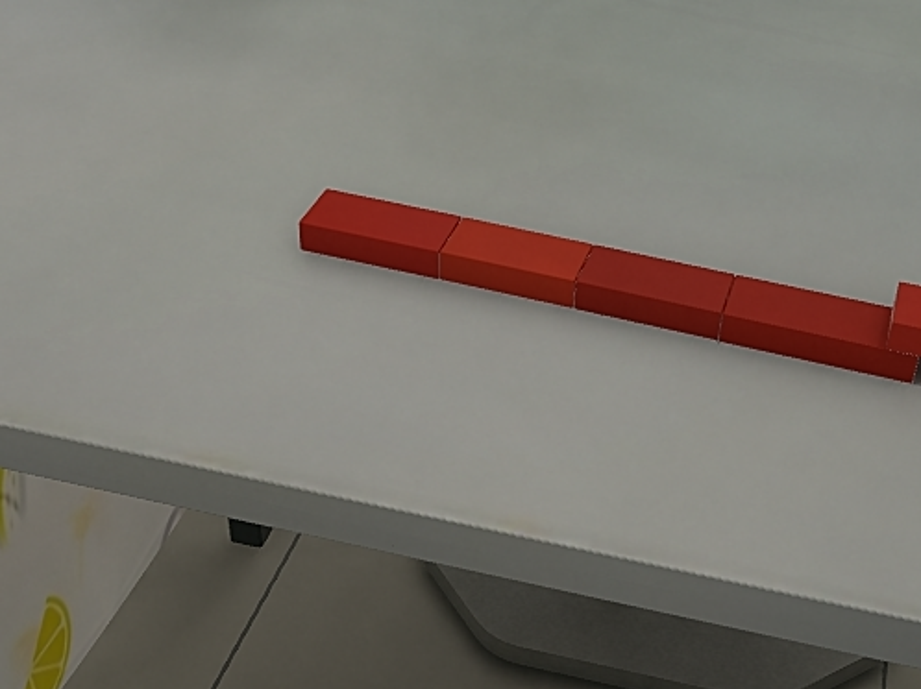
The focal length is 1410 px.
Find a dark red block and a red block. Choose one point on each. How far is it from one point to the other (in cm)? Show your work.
Dark red block: pixel (674, 300), depth ~ 53.3 cm
Red block: pixel (483, 246), depth ~ 55.1 cm
Offset in the image plane ~ 7.7 cm
Depth offset = 55.1 - 53.3 = 1.8 cm
Straight-line distance = sqrt(offset in the image plane**2 + depth offset**2) = sqrt(7.7**2 + 1.8**2) = 7.9 cm
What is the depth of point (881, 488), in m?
0.478
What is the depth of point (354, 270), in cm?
55.5
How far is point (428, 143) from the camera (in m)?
0.638
